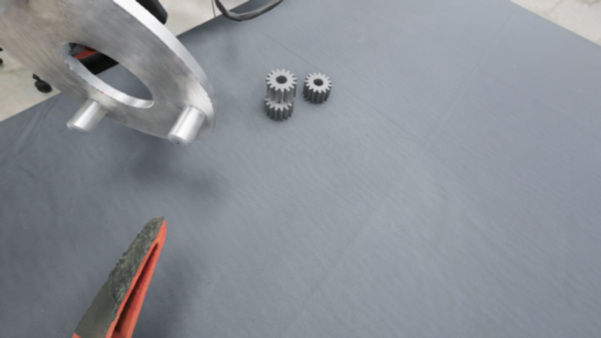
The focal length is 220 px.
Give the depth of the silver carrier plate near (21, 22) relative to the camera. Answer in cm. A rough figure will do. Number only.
12

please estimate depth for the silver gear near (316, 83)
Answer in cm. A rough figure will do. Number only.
35

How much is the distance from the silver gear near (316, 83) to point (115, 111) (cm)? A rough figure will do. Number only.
26

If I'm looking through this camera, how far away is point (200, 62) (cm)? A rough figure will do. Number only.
36

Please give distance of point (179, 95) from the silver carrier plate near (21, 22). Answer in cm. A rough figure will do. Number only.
8

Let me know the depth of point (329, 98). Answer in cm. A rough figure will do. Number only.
36

